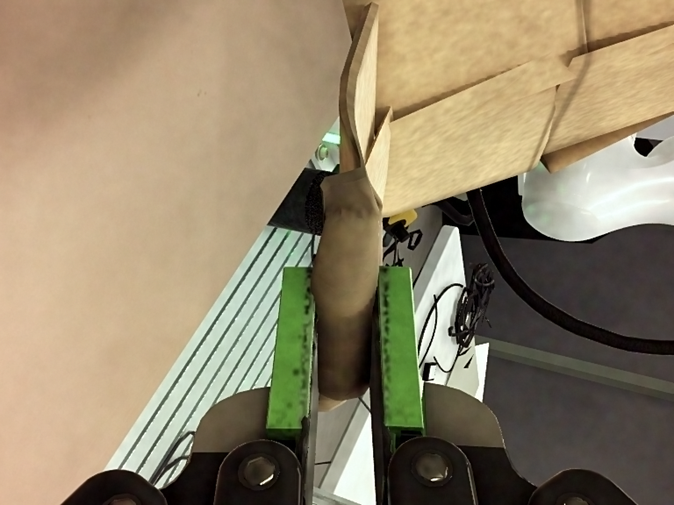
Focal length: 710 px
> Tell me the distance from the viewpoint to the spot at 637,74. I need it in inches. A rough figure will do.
10 in
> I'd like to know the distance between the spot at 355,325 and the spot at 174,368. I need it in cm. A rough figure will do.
70 cm
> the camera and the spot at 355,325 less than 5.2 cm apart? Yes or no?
no
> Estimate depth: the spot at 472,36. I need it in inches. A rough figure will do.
9 in
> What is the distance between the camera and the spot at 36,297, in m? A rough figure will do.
0.42 m
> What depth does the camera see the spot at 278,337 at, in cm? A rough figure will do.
12 cm
